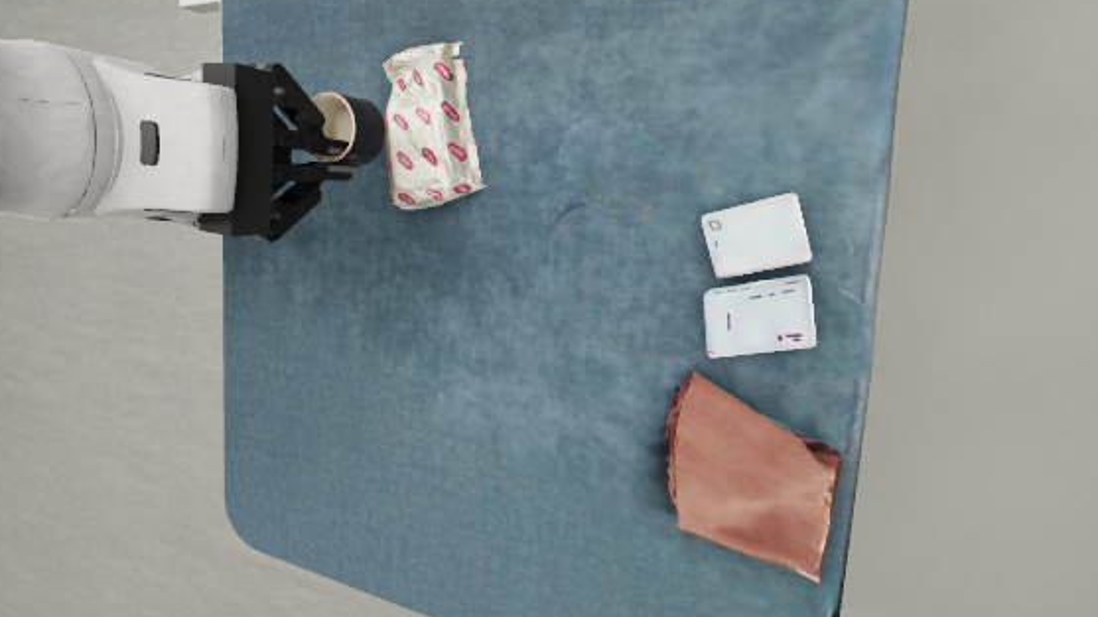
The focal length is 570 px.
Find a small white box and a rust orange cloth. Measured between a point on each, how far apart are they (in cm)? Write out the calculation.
Small white box: at (781, 215), depth ≈ 42.7 cm
Rust orange cloth: at (728, 485), depth ≈ 46.3 cm
Gap in the image plane ≈ 21.9 cm
Depth gap = 46.3 - 42.7 = 3.6 cm
Straight-line distance = √(gap in the image plane² + depth gap²) = √(21.9² + 3.6²) = 22.2 cm
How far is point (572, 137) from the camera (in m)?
0.51
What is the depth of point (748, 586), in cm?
48.6
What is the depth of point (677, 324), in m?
0.49
